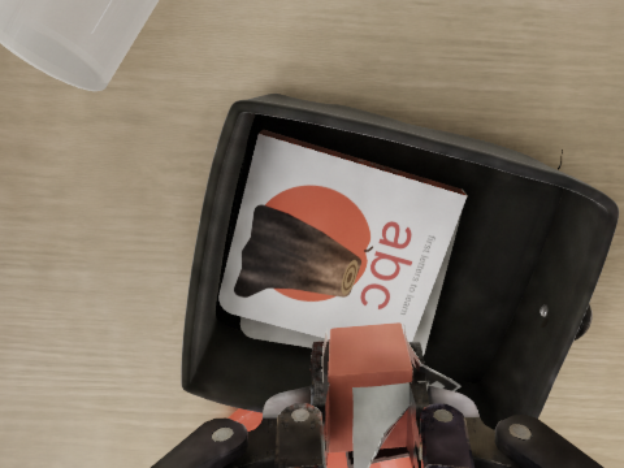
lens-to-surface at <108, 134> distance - 10 inches
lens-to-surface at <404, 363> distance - 6 inches
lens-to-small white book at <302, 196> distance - 9 inches
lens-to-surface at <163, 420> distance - 12 inches
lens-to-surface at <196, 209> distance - 11 inches
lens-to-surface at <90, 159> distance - 10 inches
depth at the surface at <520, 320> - 10 inches
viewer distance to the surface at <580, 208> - 9 inches
